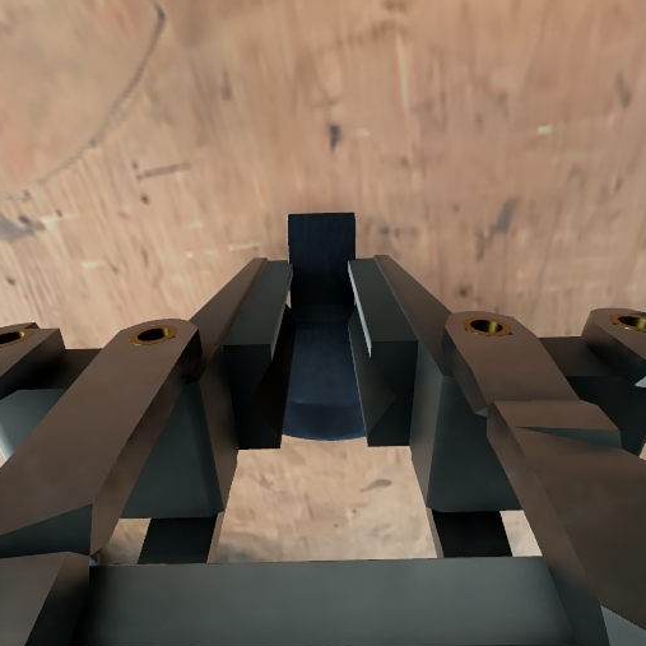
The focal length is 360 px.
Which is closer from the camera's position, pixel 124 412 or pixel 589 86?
pixel 124 412

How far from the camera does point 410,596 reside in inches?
0.91

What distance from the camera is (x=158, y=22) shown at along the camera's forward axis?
0.097 metres

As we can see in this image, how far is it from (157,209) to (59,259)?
0.130ft

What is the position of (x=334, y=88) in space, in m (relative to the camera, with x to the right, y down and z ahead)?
(0.003, -0.067, 0.103)

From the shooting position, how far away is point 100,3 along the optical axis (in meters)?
0.095

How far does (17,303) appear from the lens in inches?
5.09

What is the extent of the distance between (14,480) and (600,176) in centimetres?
15.1

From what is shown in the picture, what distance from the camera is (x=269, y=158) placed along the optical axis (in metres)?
0.111

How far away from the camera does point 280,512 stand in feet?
0.567

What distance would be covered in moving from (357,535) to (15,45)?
0.223 metres

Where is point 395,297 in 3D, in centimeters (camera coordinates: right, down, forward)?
(1.5, -0.5, 7.5)

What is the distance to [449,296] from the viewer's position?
129mm

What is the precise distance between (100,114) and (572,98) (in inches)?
5.40

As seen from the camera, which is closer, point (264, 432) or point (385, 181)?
point (264, 432)

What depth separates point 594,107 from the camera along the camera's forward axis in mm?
106

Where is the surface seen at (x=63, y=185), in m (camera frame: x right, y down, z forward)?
(-0.081, -0.043, 0.113)

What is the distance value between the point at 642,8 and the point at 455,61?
0.049 m

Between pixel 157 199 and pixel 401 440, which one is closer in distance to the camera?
pixel 401 440

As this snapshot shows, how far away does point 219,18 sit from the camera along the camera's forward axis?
0.097m

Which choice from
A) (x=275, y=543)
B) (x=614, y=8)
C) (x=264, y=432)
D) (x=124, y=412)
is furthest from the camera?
(x=275, y=543)

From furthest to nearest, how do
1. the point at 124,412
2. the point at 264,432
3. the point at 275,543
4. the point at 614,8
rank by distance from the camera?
the point at 275,543 → the point at 614,8 → the point at 264,432 → the point at 124,412

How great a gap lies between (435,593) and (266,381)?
0.052m
